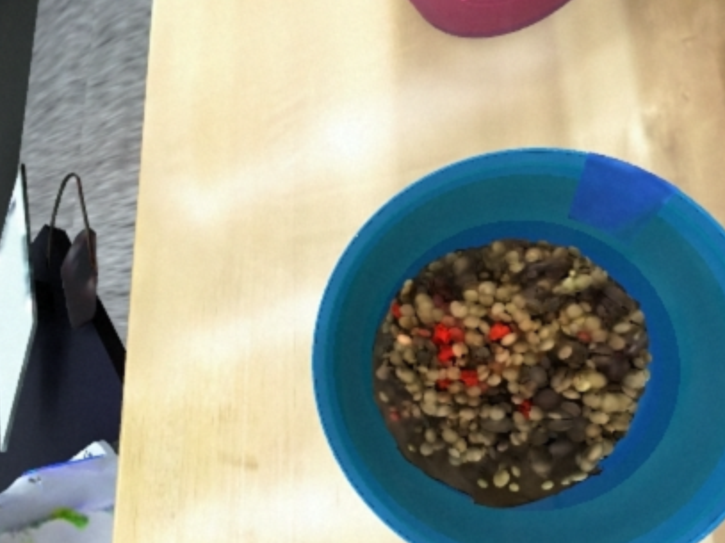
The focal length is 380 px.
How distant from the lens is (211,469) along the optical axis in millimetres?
191

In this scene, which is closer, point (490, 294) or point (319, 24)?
point (490, 294)

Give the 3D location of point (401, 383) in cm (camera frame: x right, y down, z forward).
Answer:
(1.5, 4.2, 13.1)

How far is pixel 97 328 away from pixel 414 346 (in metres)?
0.602

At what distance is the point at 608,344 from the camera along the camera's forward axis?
0.375 ft

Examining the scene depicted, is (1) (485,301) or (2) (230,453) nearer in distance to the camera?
(1) (485,301)

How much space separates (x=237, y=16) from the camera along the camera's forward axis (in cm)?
27.5

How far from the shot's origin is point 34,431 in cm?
57.0

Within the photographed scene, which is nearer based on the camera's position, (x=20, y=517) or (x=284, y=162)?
(x=284, y=162)

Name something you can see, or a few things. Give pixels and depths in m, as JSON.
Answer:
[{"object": "blue bowl", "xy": [700, 422], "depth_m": 0.092}]

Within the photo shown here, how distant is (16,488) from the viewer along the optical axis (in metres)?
0.366

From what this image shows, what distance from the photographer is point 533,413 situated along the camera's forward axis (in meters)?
0.116

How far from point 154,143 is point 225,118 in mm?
60

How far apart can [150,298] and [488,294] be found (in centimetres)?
20.9

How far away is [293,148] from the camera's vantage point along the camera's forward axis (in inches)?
8.93

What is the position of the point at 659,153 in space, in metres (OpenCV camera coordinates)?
(0.117, -0.044, 0.149)

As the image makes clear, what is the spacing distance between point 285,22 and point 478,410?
0.251 m

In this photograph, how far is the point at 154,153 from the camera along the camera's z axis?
276 millimetres
